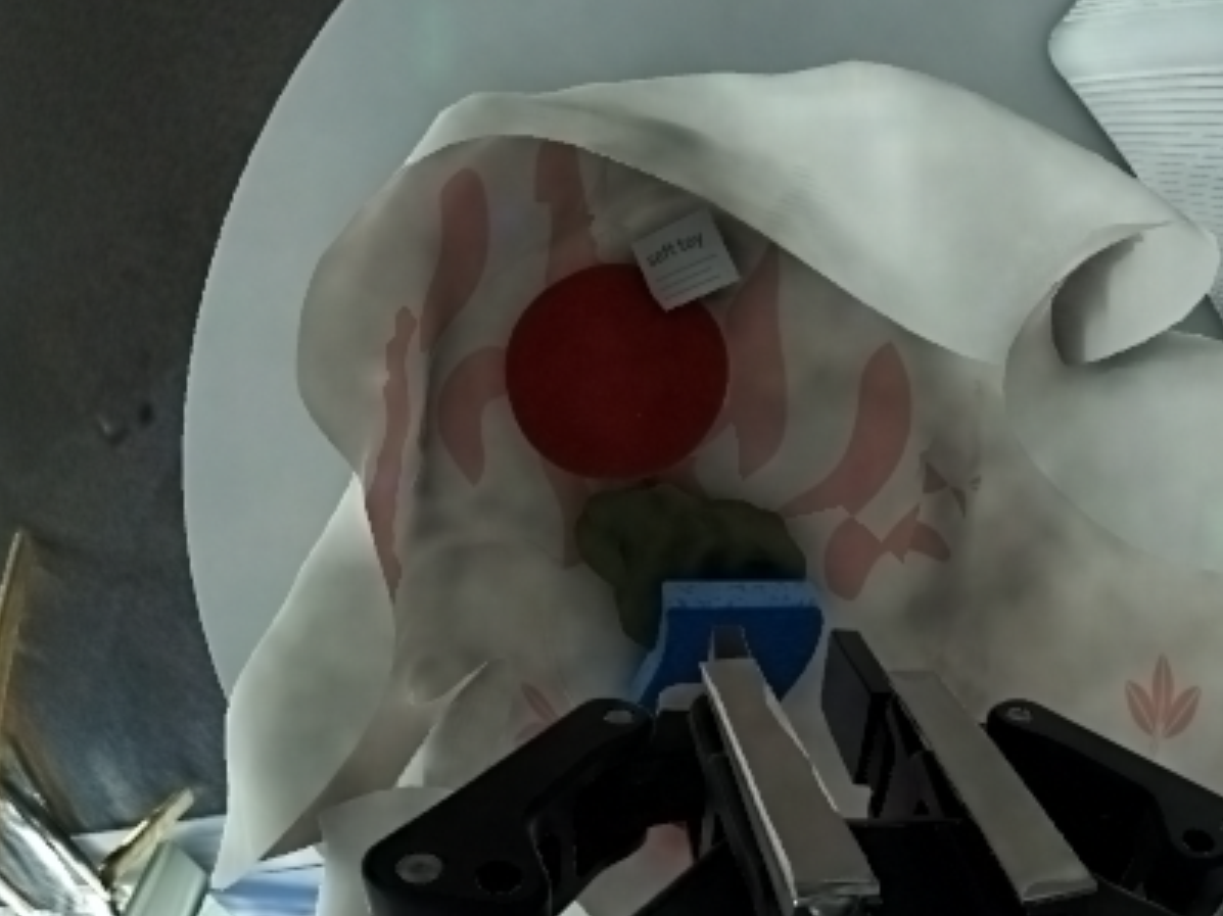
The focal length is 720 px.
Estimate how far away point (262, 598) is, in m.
0.308
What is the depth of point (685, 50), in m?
0.220
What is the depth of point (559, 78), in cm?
22.3
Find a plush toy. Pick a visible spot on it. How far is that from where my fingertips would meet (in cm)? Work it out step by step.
Where the fingertips would meet: at (780, 666), depth ≈ 16.8 cm
Plush toy: at (617, 384), depth ≈ 20.4 cm
Ahead = object depth - fingertip depth = 20.4 - 16.8 = 3.6 cm
Right of the fingertips ≈ -4.0 cm
Down from the fingertips ≈ -7.4 cm
Distance = √(ahead² + right² + down²) = √(3.6² + (-4.0)² + (-7.4)²) = 9.1 cm
